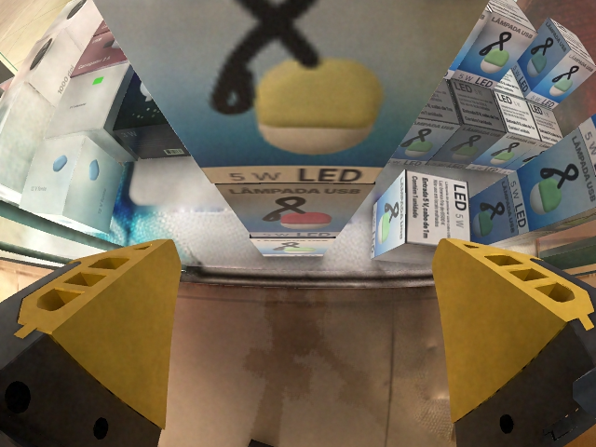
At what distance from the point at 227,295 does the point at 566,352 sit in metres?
0.372

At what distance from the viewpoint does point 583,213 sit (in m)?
0.125

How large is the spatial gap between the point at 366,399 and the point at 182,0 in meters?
0.426

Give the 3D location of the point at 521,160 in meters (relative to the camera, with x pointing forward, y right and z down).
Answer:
(0.270, 0.284, -0.080)

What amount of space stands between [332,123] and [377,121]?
11 mm

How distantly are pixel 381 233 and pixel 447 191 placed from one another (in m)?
0.076

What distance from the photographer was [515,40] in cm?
16.2

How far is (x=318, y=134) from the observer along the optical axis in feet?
0.222

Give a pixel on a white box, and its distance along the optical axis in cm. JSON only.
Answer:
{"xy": [58, 168], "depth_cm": 21.4}

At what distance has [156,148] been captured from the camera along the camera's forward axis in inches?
11.23

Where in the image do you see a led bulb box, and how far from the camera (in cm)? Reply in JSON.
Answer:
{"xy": [495, 60], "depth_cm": 19.4}

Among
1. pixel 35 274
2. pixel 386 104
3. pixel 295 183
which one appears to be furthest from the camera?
pixel 35 274

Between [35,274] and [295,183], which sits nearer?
[295,183]

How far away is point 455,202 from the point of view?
199mm

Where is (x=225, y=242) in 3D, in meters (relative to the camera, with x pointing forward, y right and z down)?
(0.285, -0.075, 0.020)

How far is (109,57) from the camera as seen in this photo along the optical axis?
0.831 ft

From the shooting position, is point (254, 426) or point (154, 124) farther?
point (254, 426)

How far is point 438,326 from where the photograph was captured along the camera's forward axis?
0.356 meters

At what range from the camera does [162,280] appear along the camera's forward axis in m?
0.082
